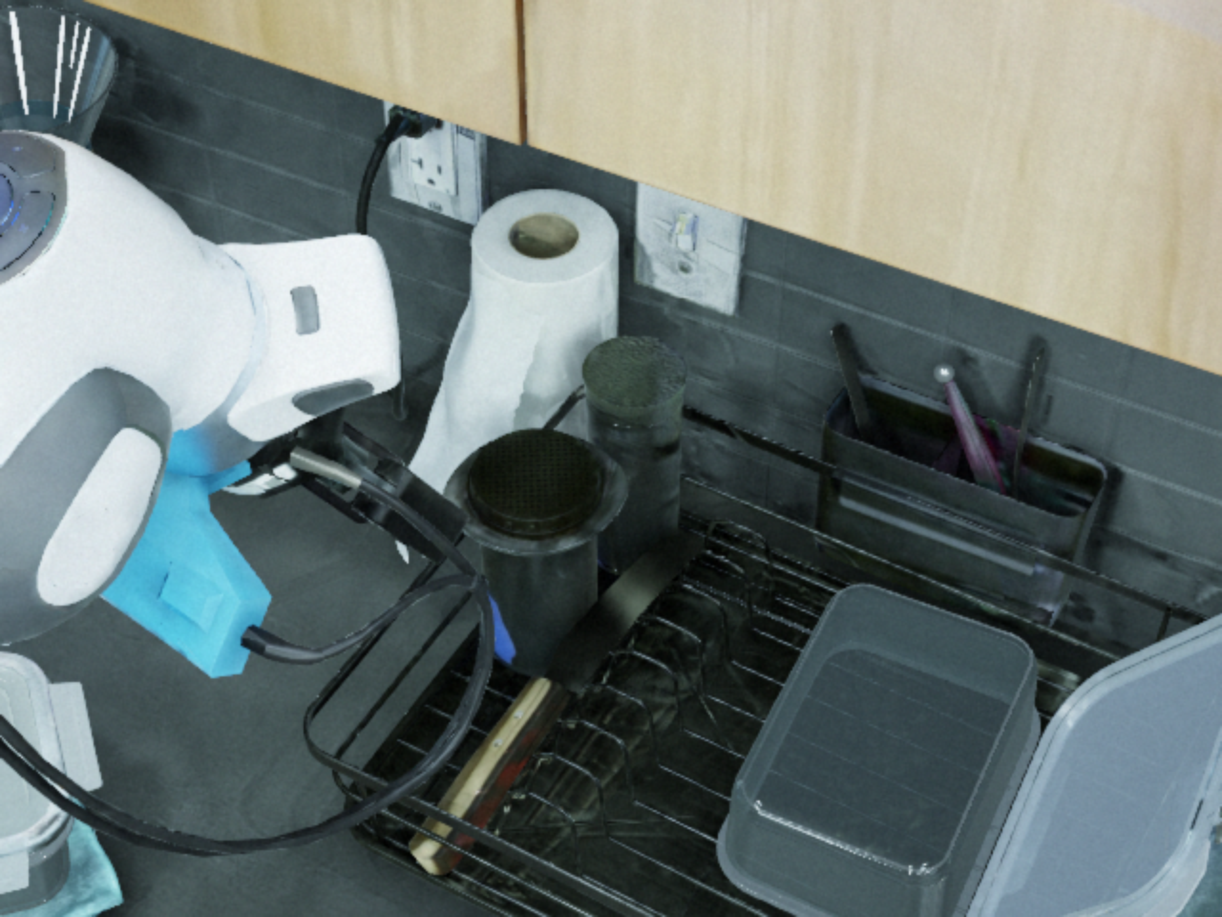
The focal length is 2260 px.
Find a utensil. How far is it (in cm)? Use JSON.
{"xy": [583, 646], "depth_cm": 121.3}
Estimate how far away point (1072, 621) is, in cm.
133.9
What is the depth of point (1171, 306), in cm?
75.6
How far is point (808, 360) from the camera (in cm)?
129.5
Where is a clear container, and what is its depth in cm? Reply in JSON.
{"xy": [902, 824], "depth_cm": 111.3}
